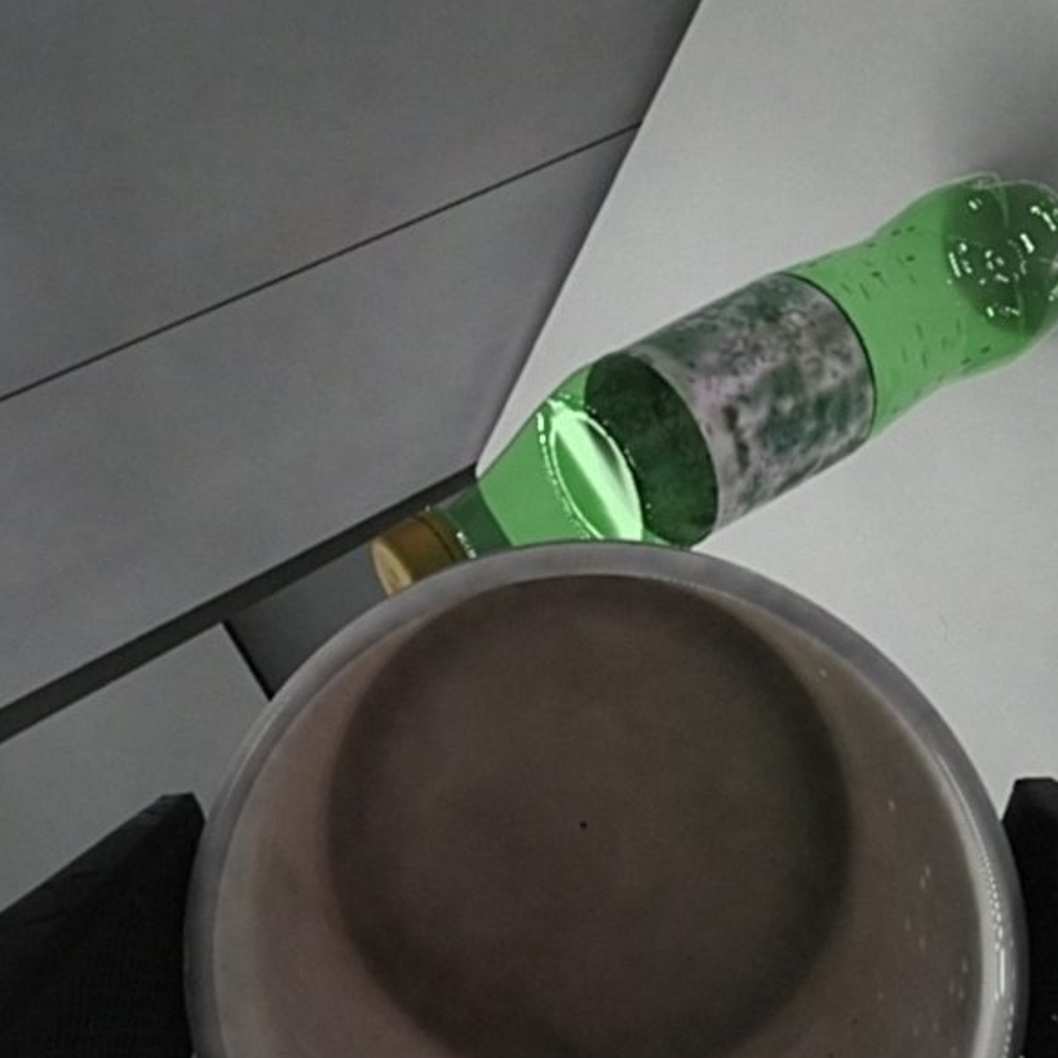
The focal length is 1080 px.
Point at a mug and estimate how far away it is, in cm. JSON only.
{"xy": [772, 1020], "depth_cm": 17.8}
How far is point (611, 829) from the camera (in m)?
0.19
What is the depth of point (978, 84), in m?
0.35
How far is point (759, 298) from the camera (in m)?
0.31
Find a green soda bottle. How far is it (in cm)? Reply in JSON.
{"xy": [599, 469], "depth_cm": 28.8}
